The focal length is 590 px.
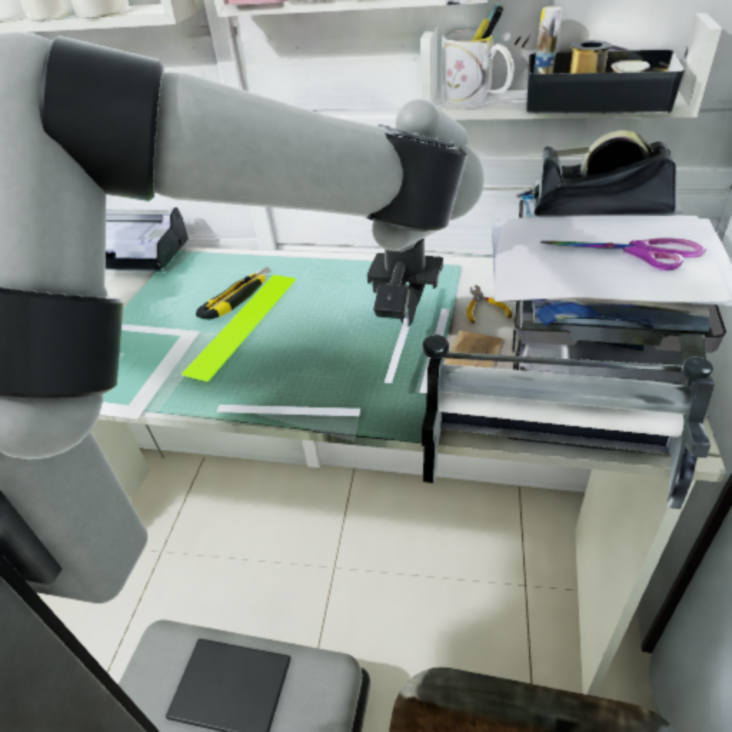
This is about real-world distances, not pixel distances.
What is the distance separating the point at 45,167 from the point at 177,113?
3.23 inches

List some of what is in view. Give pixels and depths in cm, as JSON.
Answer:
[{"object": "roller laminator", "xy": [475, 401], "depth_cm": 72.3}, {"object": "black tape dispenser", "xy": [651, 193], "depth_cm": 86.0}]

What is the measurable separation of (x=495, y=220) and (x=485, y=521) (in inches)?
32.40

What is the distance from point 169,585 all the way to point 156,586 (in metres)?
0.03

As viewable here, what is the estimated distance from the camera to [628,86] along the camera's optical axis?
2.727 feet

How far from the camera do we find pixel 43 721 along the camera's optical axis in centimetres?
55.2

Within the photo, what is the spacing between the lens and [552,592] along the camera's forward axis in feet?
4.62

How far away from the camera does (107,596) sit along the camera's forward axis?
589 millimetres

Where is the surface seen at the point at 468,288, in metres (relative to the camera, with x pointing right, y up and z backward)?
(0.183, 0.140, -1.049)

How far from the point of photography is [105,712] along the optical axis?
2.120 ft

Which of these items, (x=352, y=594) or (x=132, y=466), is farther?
(x=132, y=466)

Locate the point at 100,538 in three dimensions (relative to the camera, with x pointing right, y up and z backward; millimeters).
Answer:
(-254, -165, -560)

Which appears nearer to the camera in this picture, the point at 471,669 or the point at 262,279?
the point at 262,279

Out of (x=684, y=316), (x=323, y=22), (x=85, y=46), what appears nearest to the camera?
(x=85, y=46)

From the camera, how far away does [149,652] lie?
1179mm

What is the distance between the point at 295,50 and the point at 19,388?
0.87 meters

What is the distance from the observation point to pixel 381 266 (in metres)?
0.86

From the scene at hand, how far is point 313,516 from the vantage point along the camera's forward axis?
162.3 cm
